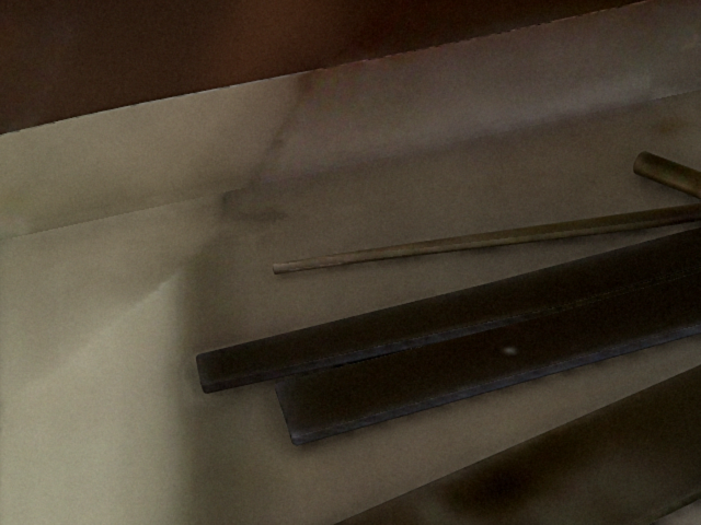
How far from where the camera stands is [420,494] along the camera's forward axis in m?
0.182

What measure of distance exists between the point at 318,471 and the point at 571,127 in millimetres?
120

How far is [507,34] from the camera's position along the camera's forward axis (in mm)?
249

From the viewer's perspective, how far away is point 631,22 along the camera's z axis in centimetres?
25.3

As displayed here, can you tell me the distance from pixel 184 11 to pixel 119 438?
9.5 cm

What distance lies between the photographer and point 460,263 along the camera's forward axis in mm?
231

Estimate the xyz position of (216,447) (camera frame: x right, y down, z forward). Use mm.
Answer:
(-26, 36, 200)

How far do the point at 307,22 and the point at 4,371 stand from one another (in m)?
0.104

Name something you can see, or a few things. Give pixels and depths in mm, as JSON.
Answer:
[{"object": "short brown rod", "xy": [687, 176], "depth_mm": 235}, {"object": "long thin rod", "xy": [552, 232], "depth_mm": 230}, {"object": "dark flat bar", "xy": [338, 406], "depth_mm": 199}]

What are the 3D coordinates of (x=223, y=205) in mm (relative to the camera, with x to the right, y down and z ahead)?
(-32, -14, 257)

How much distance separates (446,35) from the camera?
247 mm

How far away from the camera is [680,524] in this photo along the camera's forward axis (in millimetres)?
176

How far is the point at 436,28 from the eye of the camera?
24.6 centimetres

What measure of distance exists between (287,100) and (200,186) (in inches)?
1.25

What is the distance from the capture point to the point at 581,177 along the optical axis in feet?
0.814

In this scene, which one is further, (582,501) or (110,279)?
(110,279)

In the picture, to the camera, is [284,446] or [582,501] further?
[284,446]

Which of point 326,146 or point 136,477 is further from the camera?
point 326,146
